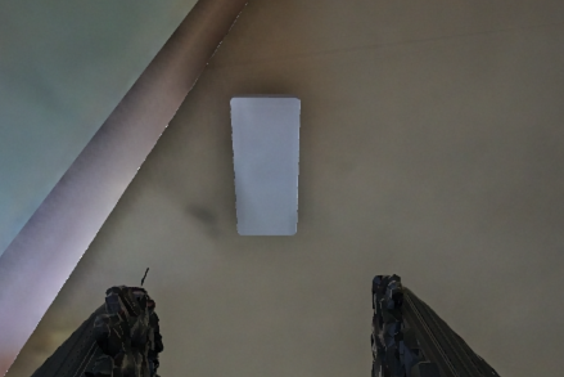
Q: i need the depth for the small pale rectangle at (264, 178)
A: The small pale rectangle at (264, 178) appears at a camera distance of 14.0 centimeters.
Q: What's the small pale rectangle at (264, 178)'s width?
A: For the small pale rectangle at (264, 178), the width is 1.2 centimeters.
